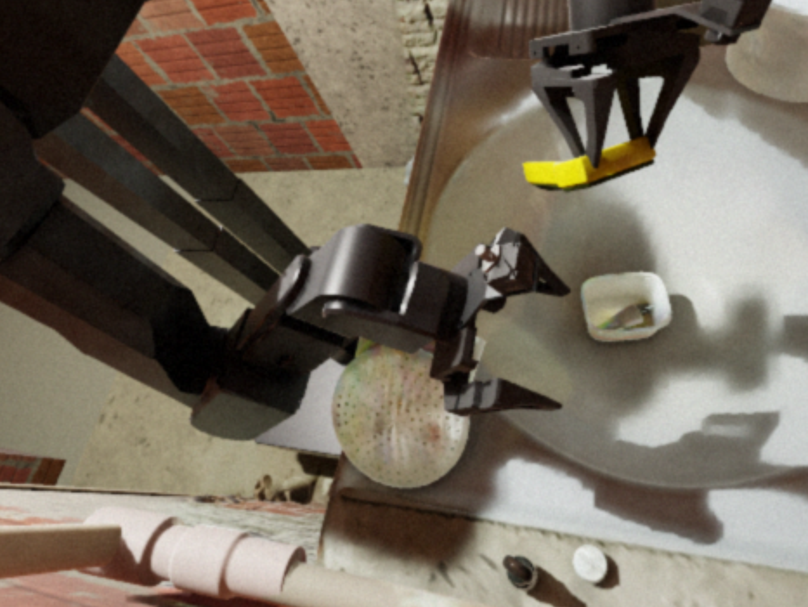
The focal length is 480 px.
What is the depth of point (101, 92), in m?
0.593
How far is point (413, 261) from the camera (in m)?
0.361
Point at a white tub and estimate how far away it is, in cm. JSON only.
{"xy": [652, 290], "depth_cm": 71.7}
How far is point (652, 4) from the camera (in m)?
0.320
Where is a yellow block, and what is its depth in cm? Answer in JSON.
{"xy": [573, 181], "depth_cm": 37.4}
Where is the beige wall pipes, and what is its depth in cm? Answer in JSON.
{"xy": [16, 548], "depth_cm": 25.6}
